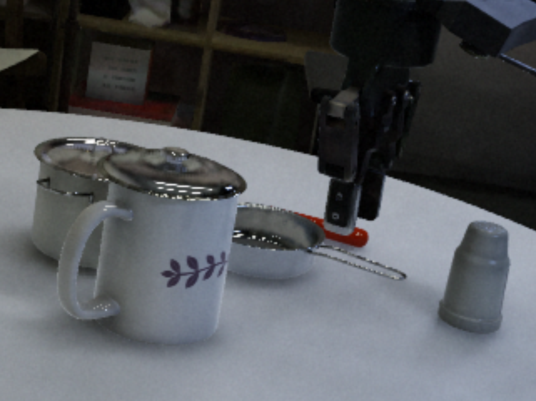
> How much is the width of the white mug at (146, 254), in cm? Just the number.
10.7
> Tell me: the white mug at (146, 254) or the small steel pan, which is nearer the camera?
white mug
